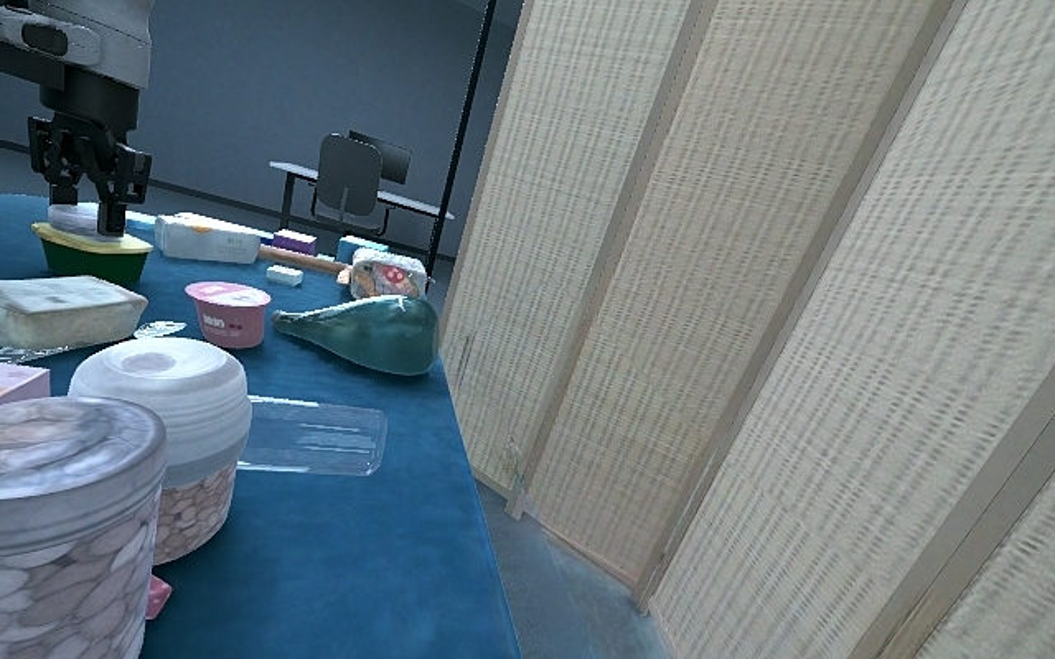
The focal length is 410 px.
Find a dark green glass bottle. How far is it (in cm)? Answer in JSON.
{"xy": [389, 338], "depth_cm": 46.6}
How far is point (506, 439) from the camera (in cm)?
143.8
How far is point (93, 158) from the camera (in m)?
0.45
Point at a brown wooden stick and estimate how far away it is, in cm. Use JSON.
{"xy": [300, 259], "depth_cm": 79.9}
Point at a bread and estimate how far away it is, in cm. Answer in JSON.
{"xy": [68, 322], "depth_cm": 35.4}
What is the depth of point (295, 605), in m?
0.22
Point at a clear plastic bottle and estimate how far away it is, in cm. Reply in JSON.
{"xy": [274, 427], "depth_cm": 28.5}
